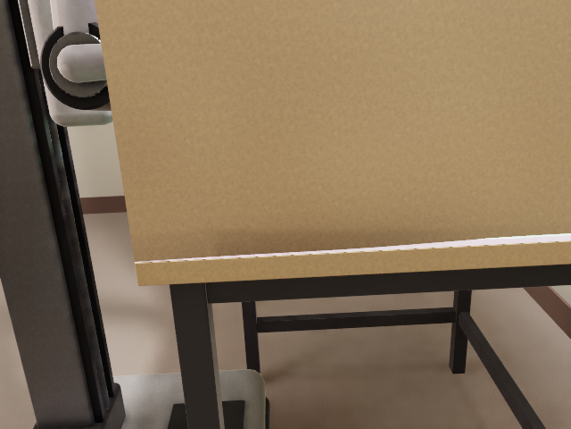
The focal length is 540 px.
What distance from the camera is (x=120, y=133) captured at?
18.16 inches

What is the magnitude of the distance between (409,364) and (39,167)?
1.150 metres

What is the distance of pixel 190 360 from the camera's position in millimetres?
559

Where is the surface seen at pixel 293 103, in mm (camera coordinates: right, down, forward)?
(6, -94, 460)

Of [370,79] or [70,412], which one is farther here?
[70,412]

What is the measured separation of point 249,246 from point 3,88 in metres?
0.480

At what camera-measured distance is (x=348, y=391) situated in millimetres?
1448

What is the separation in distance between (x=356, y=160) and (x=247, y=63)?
0.126 metres

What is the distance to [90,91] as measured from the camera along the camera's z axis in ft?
1.774

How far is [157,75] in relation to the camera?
1.466ft

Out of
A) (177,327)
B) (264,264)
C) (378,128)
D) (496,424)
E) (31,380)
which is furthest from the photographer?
(496,424)

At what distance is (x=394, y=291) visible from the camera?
0.543 metres

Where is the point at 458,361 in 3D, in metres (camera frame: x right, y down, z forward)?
(0.473, 0.402, 1.480)

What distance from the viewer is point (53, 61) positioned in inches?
21.17

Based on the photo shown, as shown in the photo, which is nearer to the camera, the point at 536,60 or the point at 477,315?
the point at 536,60

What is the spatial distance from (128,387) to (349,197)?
0.893 m

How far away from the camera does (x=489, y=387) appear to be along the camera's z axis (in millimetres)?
1436

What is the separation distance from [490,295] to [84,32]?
1.704 meters

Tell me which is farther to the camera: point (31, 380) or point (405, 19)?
point (31, 380)

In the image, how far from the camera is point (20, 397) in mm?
1483

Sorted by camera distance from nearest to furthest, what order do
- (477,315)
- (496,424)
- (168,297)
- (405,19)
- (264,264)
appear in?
(405,19)
(264,264)
(496,424)
(477,315)
(168,297)

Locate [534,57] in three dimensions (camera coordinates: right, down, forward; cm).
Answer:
(21.3, -13.4, 46.1)

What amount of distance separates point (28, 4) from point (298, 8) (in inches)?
17.85
